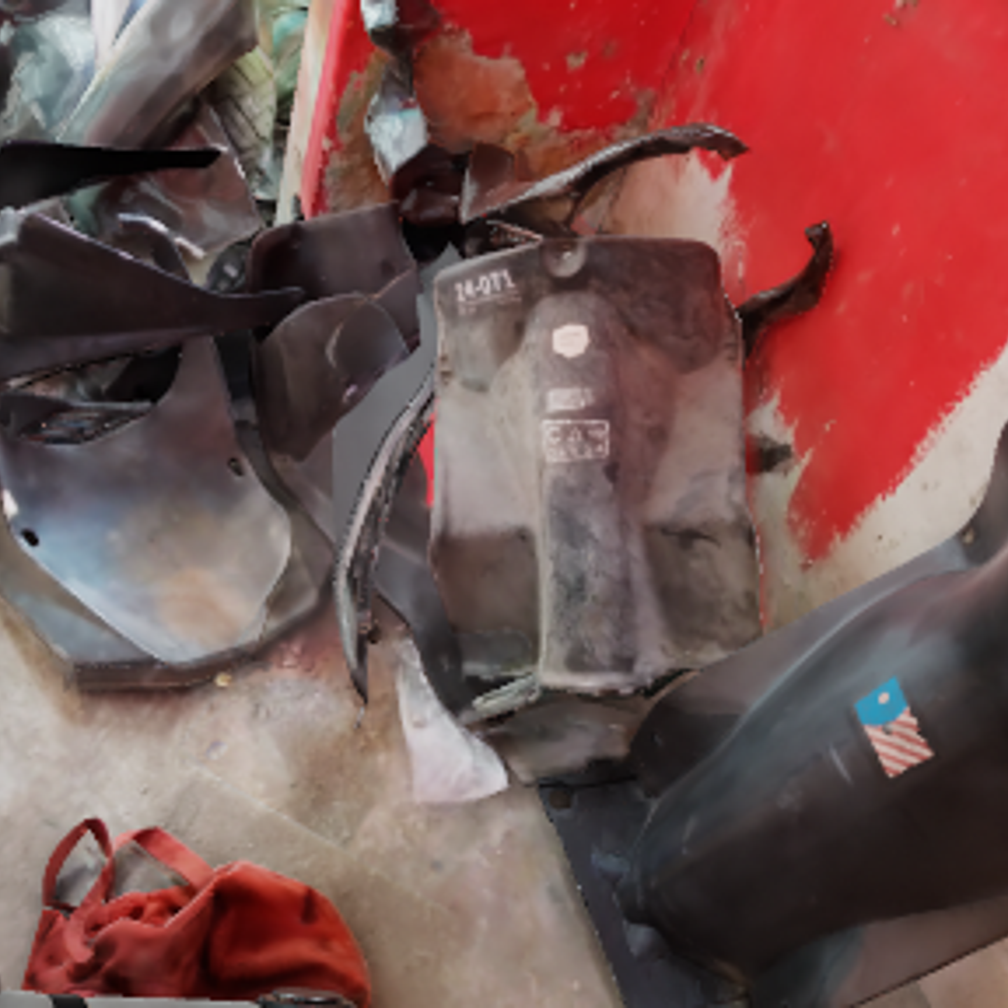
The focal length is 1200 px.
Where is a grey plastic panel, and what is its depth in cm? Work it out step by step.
Location: (645, 439)
Edge pixels: (568, 238), (604, 695)
Span in pixels = √((604 − 568)² + (695 − 238)²) = 458 px
Real span ≈ 42.3 cm
Distance = focal length × real span / span in pixels = 1200 × 42.3 / 458 = 110.8 cm
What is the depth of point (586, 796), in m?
1.183
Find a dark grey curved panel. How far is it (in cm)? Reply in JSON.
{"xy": [988, 806], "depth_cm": 92.6}
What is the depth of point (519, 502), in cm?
117.4
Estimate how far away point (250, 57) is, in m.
1.474
